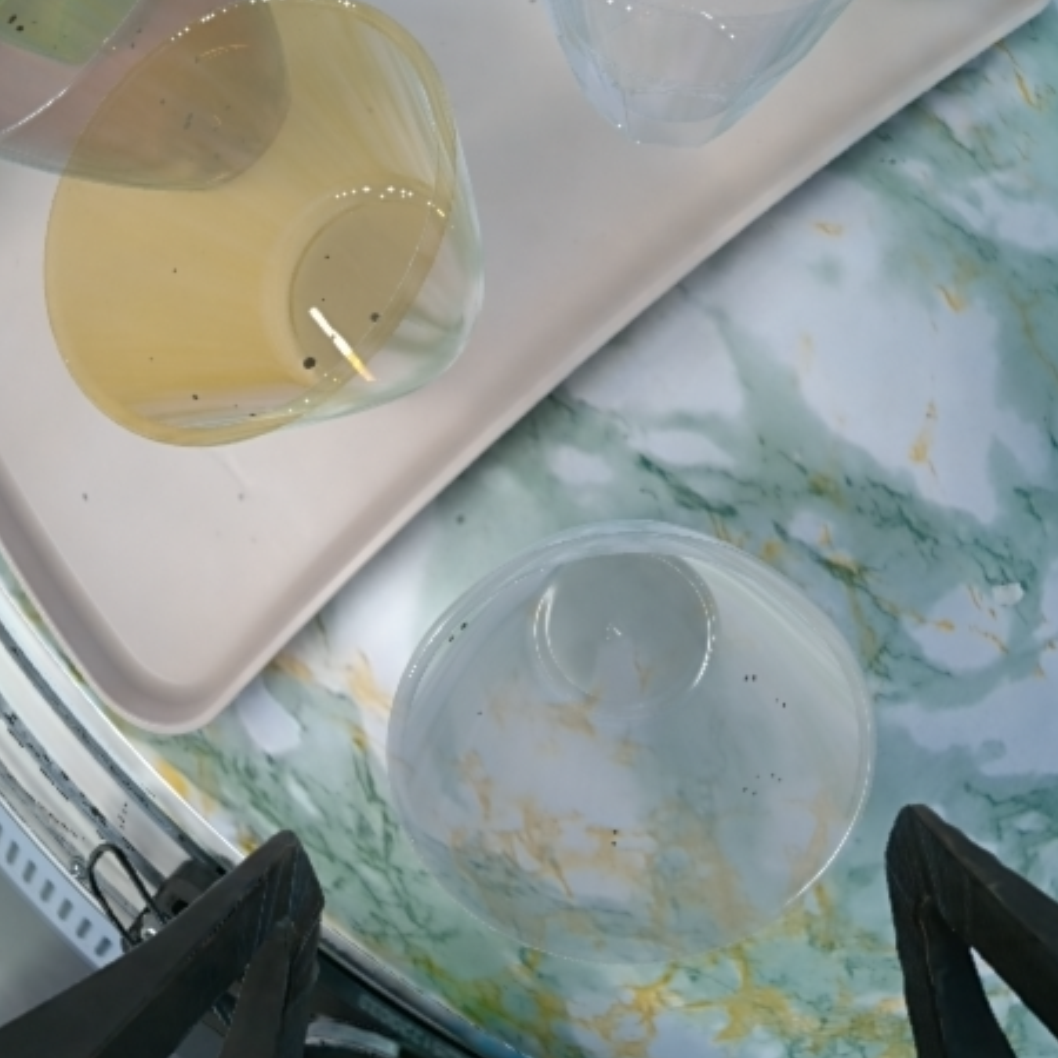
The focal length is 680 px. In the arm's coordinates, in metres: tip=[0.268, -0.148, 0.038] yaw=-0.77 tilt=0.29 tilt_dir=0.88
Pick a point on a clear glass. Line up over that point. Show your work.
Clear glass: at (607, 713)
Where the gripper would land: (603, 691)
Offset right in the image ~ 0.001 m
Offset up in the image ~ -0.006 m
Image right, in the arm's axes = (cos(yaw), sin(yaw)) = (cos(-0.77), sin(-0.77)) = (0.718, -0.696)
Image up, in the arm's axes = (-sin(yaw), cos(yaw)) = (0.696, 0.718)
Move = offset right * image right + offset up * image up = 0.001 * (0.718, -0.696) + (-0.006) * (0.696, 0.718) = (-0.003, -0.005) m
Target = tip + move = (0.268, -0.148) + (-0.003, -0.005) = (0.265, -0.153) m
Distance to move = sqrt((-0.003)**2 + (-0.005)**2) = 0.006 m
Lined up to begin with (within 0.02 m)? 0.006 < 0.02, so yes
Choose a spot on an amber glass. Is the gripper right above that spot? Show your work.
Amber glass: at (278, 245)
Where the gripper would land: (603, 691)
Offset right in the image ~ -0.076 m
Offset up in the image ~ 0.117 m
Image right, in the arm's axes = (cos(yaw), sin(yaw)) = (cos(-0.77), sin(-0.77)) = (0.718, -0.696)
Image up, in the arm's axes = (-sin(yaw), cos(yaw)) = (0.696, 0.718)
Move = offset right * image right + offset up * image up = -0.076 * (0.718, -0.696) + 0.117 * (0.696, 0.718) = (0.027, 0.137) m
Target = tip + move = (0.268, -0.148) + (0.027, 0.137) = (0.295, -0.011) m
Distance to move = sqrt(0.027**2 + 0.137**2) = 0.140 m
Lined up (within 0.02 m)? 0.140 >= 0.02, so no
